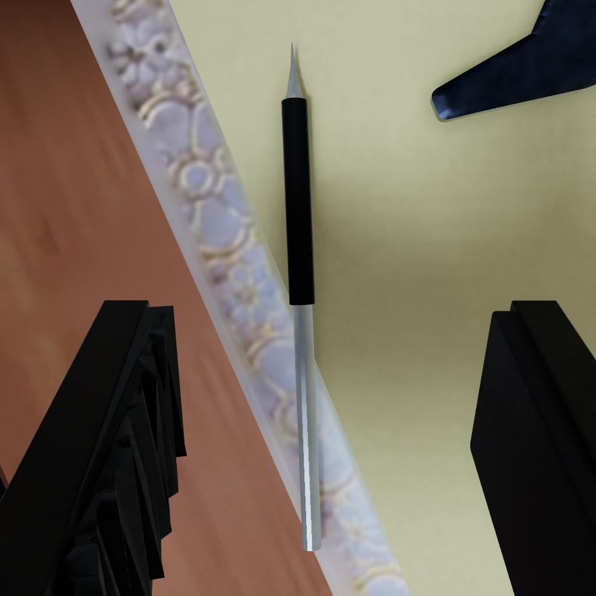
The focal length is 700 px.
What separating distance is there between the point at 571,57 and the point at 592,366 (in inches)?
3.88

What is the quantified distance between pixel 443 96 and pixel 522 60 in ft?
0.065

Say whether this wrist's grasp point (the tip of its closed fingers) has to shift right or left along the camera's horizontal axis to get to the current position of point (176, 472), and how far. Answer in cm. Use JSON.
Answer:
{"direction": "left", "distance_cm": 2.3}

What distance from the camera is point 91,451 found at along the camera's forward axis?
0.245 ft

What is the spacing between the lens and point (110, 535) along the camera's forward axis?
2.74 inches

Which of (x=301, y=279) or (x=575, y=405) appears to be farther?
(x=301, y=279)

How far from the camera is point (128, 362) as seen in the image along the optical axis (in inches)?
3.45

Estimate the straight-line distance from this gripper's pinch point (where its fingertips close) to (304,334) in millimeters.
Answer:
62

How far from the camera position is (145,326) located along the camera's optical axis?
0.095 metres

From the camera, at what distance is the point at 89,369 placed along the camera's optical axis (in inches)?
3.43

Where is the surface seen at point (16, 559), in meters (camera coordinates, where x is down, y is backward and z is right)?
(0.024, -0.063, -0.025)

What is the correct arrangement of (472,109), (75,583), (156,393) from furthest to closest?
(472,109) > (156,393) > (75,583)

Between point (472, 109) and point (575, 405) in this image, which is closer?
point (575, 405)

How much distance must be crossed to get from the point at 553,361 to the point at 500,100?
89mm

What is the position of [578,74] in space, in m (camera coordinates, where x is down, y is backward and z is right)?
(-0.051, -0.160, 0.064)

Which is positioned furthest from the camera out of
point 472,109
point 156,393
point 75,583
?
point 472,109

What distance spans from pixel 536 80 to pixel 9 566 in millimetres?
146

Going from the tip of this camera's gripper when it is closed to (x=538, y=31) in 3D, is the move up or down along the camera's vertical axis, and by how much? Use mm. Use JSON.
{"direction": "up", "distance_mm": 73}

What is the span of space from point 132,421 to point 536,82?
0.408 feet

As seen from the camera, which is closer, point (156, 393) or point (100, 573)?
point (100, 573)

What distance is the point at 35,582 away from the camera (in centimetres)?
6.1

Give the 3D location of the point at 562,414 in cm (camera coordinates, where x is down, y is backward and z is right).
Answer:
(1.4, -8.1, 3.1)

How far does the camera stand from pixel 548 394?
84 millimetres

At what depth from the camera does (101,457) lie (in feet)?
0.246

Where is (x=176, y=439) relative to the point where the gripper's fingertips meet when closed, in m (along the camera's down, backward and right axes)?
(0.009, -0.001, -0.024)

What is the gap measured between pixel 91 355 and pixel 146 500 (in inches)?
0.77

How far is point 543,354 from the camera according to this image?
0.090 meters
